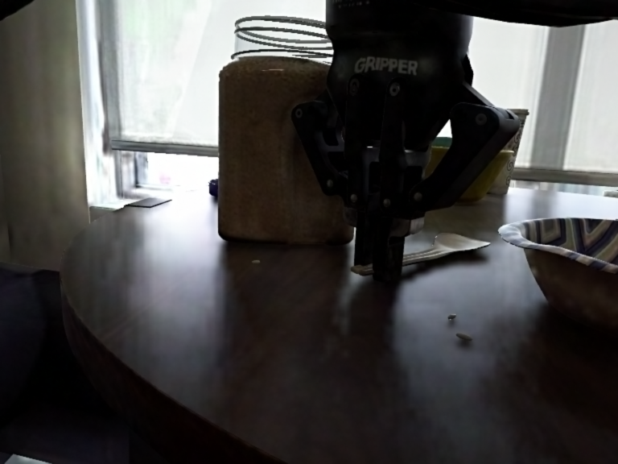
1. How far is the cream spoon at 461,243 away from pixel 250,60?
(a) 9.1 centimetres
(b) 19.9 centimetres
b
2. Calculate the distance from pixel 129,247 to pixel 566,441.
(a) 49.1 centimetres
(b) 15.0 centimetres
(c) 27.1 centimetres
c
3. Camera distance of the cream spoon at 461,243?
(a) 35.7 centimetres
(b) 17.5 centimetres
a
4. Looking at this photo, is pixel 525,453 or pixel 57,403 farther from where the picture was taken?
(a) pixel 57,403
(b) pixel 525,453
a
5. Is the camera more than 17 centimetres away from pixel 459,6?
(a) Yes
(b) No
b
6. Which has more distance from the camera: pixel 566,441 or pixel 250,60?
(a) pixel 566,441
(b) pixel 250,60
b
